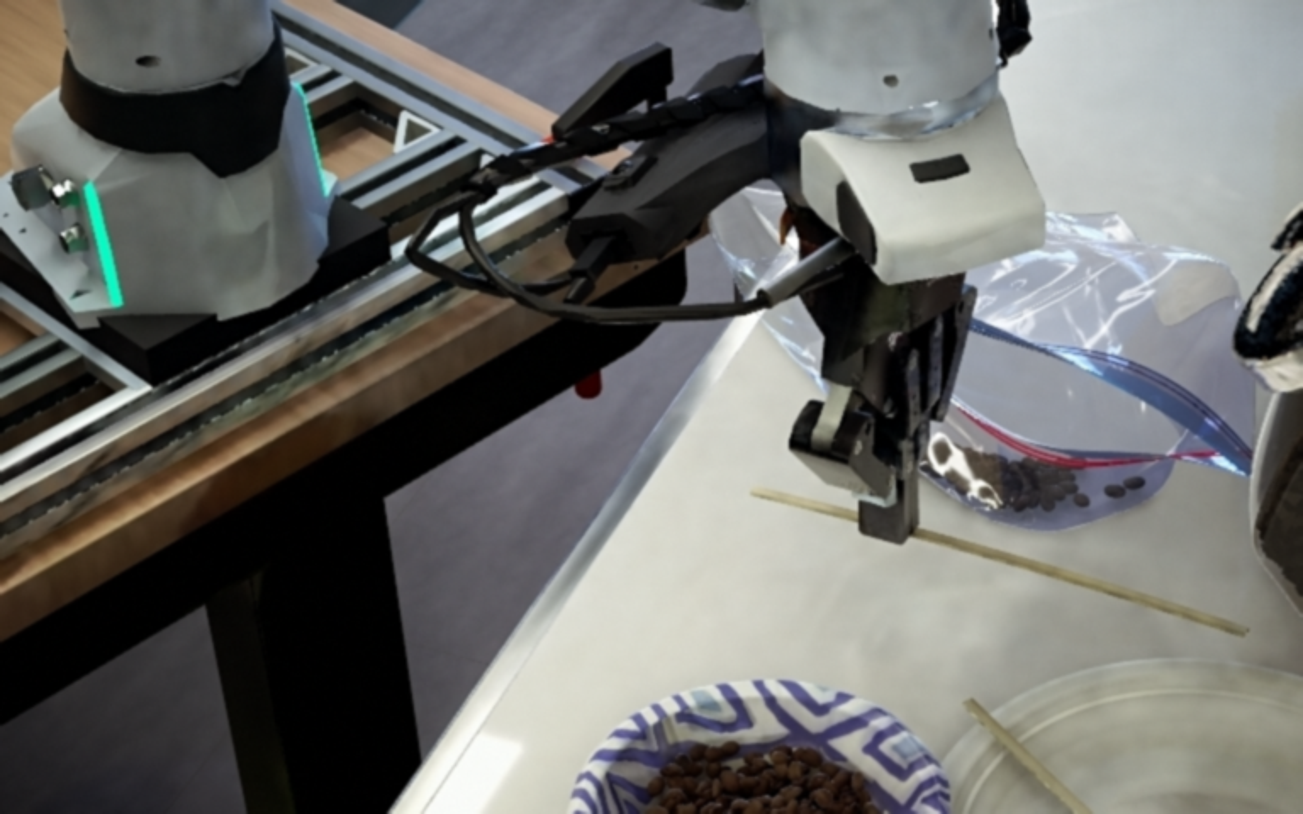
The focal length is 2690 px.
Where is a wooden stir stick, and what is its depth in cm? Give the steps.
Location: (988, 551)
Edge pixels: (914, 531), (1248, 631)
Span in the image = √((1248 - 914)² + (631 - 531)²) = 349 px
Actual span ≈ 14.6 cm
Depth = focal length · actual span / span in the image = 2690 · 14.6 / 349 = 112.5 cm
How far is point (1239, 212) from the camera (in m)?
1.450
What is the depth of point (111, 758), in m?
2.392
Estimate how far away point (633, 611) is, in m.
1.211
